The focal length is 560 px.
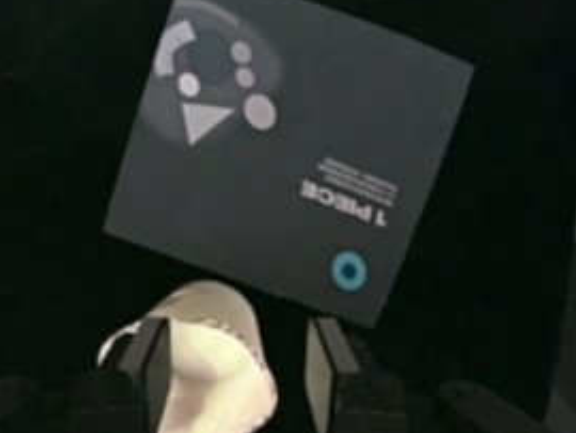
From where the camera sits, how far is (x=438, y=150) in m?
0.19

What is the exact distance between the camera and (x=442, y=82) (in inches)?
7.27

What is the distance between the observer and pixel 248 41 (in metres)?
0.18

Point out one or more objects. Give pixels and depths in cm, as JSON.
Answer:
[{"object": "black product box", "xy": [261, 165], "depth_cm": 19.2}]

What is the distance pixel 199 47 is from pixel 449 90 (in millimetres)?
86

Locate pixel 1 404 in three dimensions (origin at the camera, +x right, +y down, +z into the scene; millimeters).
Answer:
(-54, 35, 93)

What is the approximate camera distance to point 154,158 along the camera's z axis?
0.19 meters

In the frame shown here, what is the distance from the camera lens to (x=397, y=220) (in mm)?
194

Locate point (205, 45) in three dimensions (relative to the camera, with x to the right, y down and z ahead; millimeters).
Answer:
(-27, -59, 185)

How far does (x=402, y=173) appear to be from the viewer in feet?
0.63

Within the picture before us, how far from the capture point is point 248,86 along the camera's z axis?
0.19m

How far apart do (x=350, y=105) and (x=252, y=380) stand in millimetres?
138

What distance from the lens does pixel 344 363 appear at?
0.403ft
